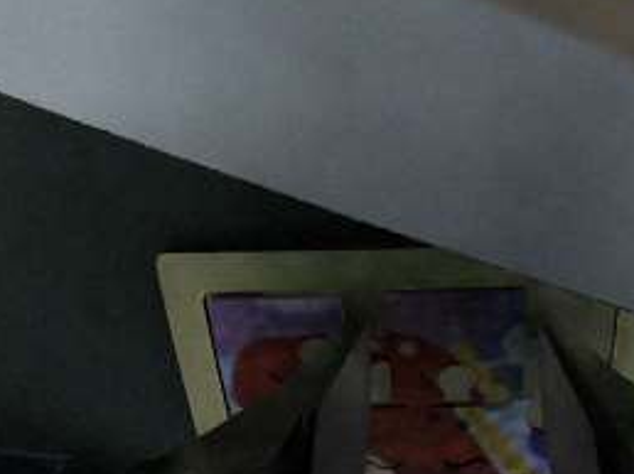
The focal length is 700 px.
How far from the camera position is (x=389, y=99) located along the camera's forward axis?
0.076 metres

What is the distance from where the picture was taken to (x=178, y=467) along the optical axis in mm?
80

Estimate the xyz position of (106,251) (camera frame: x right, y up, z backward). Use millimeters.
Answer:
(-49, -4, -158)

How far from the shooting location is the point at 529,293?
144mm

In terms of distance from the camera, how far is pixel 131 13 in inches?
3.00

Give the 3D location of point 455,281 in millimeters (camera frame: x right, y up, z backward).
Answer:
(28, -9, -142)

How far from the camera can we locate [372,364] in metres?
0.154

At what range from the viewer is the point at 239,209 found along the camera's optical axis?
0.148m

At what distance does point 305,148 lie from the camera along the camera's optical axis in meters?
0.080

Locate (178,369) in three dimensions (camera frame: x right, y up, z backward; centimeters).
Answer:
(-3.5, -3.2, -16.9)

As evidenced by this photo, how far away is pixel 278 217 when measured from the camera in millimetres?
148

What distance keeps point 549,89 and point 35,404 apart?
0.164m

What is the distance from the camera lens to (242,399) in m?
0.163
